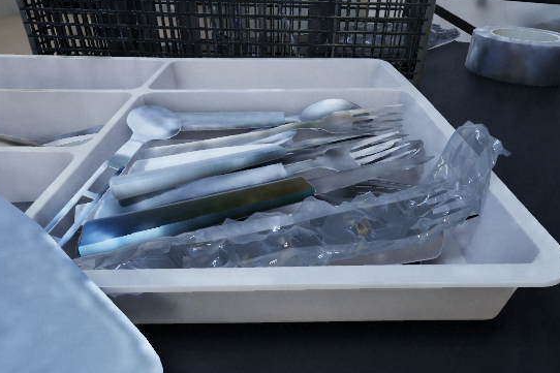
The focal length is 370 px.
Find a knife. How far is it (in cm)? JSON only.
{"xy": [257, 201], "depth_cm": 18.6}
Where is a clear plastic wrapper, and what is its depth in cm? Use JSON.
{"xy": [468, 164], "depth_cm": 18.4}
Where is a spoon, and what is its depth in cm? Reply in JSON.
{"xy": [156, 118], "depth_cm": 28.3}
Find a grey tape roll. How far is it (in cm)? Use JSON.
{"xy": [541, 64], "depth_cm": 43.8}
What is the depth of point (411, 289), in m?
0.148
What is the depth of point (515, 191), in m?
0.258
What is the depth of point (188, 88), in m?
0.387
